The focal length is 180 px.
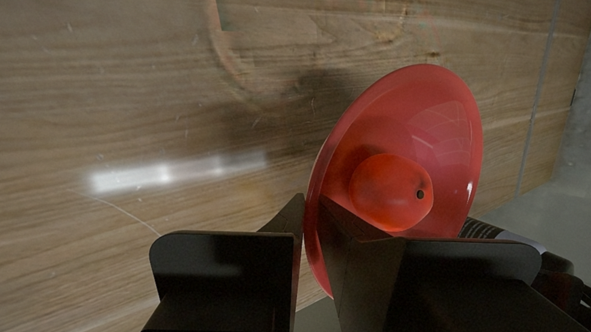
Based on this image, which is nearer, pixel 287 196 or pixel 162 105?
pixel 162 105

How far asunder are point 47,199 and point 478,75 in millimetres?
598

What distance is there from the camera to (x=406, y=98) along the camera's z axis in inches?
5.05

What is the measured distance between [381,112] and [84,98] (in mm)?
234

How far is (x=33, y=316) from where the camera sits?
0.16 metres

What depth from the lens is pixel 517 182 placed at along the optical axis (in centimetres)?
49.5

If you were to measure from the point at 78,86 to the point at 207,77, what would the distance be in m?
0.10

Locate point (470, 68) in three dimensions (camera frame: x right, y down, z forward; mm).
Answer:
(304, -171, 323)

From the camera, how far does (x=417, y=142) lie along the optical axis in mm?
164

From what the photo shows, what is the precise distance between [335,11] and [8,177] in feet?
1.09

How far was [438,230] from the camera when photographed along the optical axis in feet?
0.54

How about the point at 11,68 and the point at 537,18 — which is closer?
the point at 11,68

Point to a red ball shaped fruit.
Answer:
(398, 181)

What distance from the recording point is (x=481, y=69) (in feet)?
1.10

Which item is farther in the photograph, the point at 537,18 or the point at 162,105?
the point at 537,18

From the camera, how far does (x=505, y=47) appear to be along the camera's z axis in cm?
35.1

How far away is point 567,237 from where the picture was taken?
0.58m

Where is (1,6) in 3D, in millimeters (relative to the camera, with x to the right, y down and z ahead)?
(-197, -107, 117)
